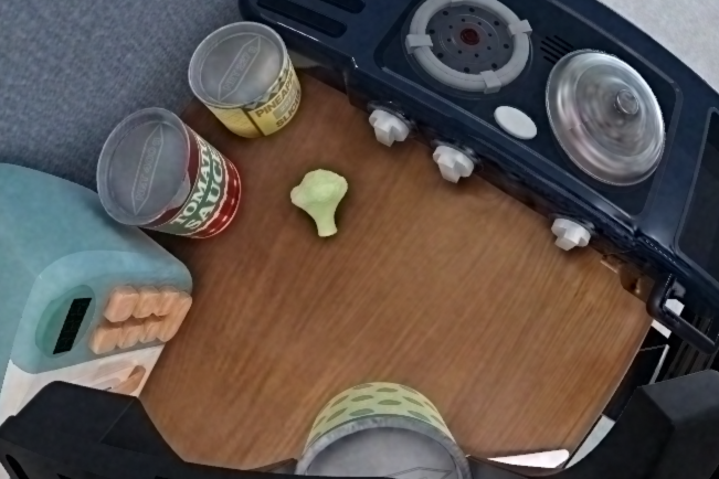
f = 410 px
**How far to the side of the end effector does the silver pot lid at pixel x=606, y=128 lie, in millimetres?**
That's 138 millimetres right.

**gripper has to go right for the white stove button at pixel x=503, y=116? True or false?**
true

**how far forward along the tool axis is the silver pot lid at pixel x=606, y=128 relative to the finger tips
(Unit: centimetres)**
It's 10.8 centimetres.

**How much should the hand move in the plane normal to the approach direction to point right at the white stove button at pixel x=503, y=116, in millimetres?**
It's 78 millimetres right and 130 millimetres up.

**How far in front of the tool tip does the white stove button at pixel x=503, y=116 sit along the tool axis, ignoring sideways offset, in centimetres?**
Looks like 13.3 centimetres.

